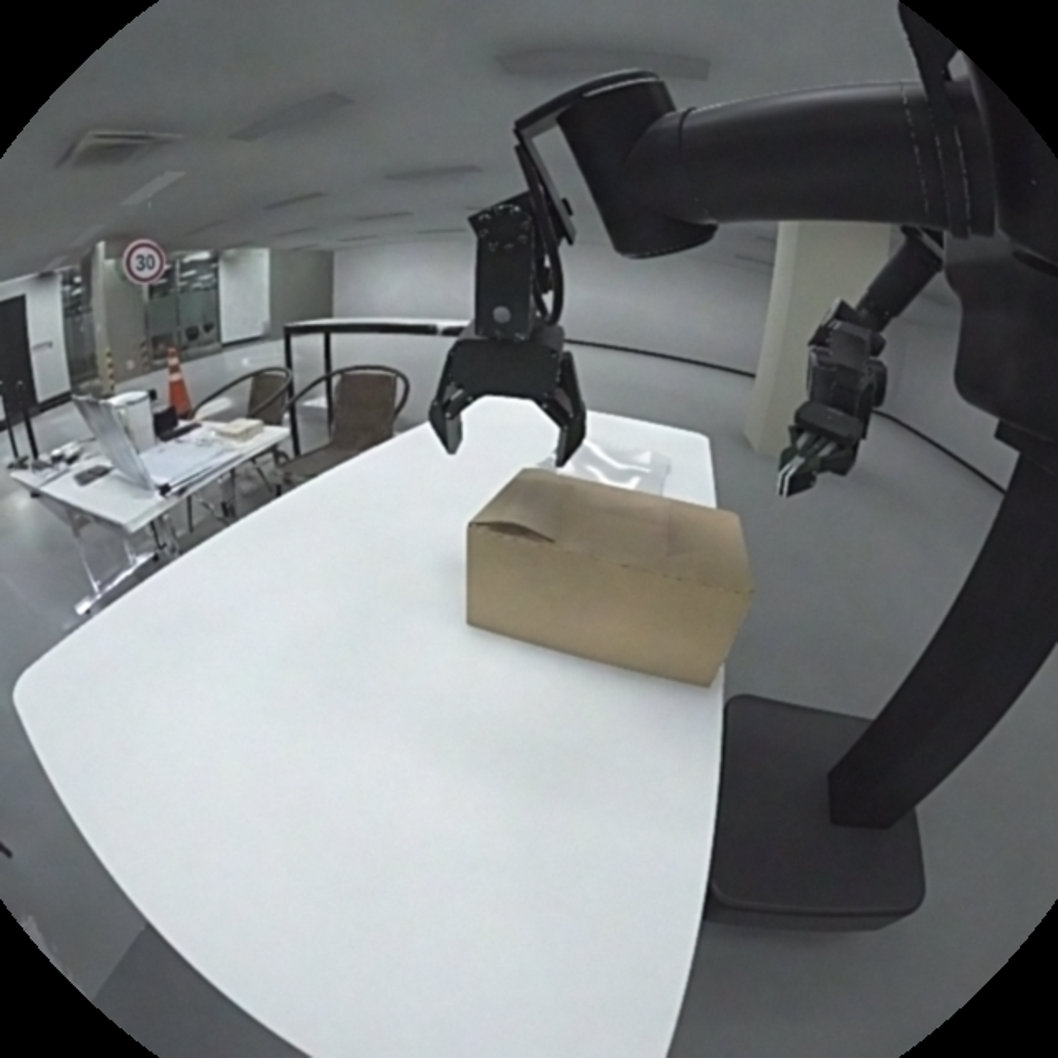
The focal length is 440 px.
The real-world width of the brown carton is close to 22cm.
